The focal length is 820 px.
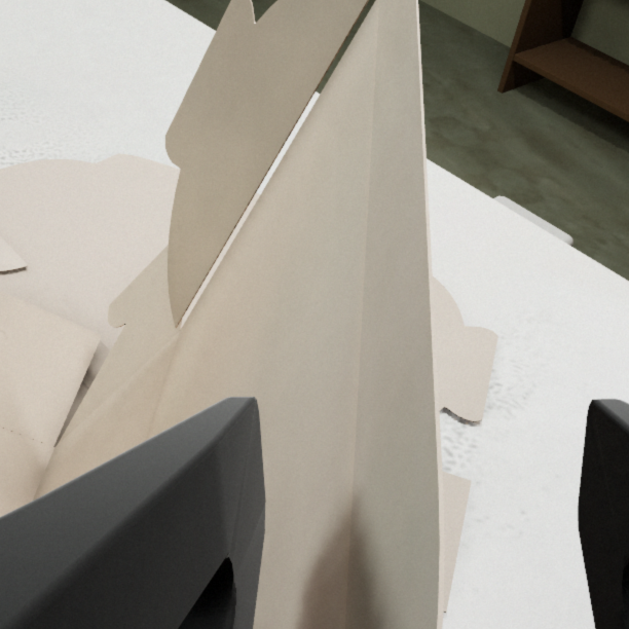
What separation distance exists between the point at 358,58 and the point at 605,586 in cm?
14.2

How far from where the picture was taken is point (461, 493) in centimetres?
33.1

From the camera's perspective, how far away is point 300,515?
0.097 metres

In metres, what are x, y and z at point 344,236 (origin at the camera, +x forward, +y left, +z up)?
(0.130, -0.005, 0.012)

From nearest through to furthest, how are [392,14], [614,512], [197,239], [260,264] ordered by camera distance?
[614,512] < [392,14] < [260,264] < [197,239]

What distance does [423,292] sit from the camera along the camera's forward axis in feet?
0.273

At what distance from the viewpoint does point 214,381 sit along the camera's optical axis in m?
0.181

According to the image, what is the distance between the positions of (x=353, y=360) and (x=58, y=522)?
6.1 cm

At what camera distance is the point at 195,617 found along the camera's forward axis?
6.7cm

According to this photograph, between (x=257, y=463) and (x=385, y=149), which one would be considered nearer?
(x=257, y=463)

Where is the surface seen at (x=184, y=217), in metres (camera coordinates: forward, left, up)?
(0.269, 0.041, 0.032)

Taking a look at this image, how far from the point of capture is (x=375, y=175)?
0.411 ft

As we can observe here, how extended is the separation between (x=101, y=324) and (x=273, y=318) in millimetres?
236

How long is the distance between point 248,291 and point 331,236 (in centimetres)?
5.4

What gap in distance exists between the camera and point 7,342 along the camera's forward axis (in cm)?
33.3

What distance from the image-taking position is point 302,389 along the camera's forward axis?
117 millimetres

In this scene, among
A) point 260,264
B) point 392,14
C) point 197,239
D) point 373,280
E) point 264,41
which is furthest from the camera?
point 197,239

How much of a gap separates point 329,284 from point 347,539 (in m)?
0.052

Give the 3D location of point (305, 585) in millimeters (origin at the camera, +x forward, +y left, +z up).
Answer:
(87, 1, -28)

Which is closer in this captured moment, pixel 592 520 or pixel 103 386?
pixel 592 520

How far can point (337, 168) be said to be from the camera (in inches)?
6.13

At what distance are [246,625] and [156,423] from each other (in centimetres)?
16.5

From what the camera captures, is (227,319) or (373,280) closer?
(373,280)
